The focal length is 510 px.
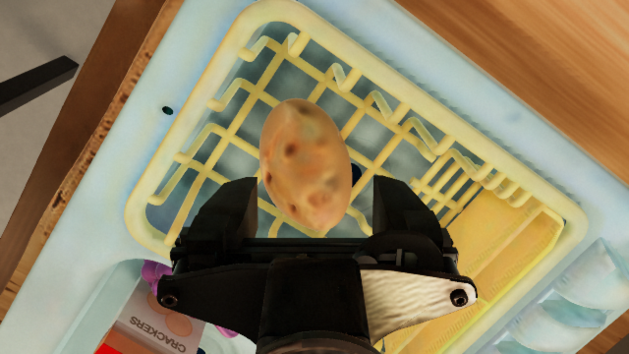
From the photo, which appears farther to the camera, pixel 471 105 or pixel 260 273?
pixel 471 105

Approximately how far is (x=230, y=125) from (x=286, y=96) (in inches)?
1.30

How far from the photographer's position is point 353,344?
0.372ft

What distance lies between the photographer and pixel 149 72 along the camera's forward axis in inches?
8.14

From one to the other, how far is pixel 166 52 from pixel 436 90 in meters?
0.11

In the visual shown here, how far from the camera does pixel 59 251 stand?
0.793ft

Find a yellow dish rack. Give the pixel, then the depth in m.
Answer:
(508, 237), 0.233 m

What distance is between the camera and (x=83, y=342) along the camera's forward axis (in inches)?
13.38

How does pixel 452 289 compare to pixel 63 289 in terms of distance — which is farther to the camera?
pixel 63 289

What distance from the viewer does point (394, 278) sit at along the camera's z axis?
157 mm

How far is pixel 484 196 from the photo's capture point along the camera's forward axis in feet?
0.86

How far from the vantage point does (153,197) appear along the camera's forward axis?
223 millimetres

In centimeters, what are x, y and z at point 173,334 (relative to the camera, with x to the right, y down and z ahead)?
(-8.0, 8.9, 28.5)

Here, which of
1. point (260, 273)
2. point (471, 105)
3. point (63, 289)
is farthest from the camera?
point (63, 289)

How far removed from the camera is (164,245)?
233mm

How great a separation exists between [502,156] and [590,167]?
0.147ft

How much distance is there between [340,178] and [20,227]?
0.24 m

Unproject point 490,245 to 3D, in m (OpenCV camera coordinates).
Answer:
(0.084, 0.032, 0.240)
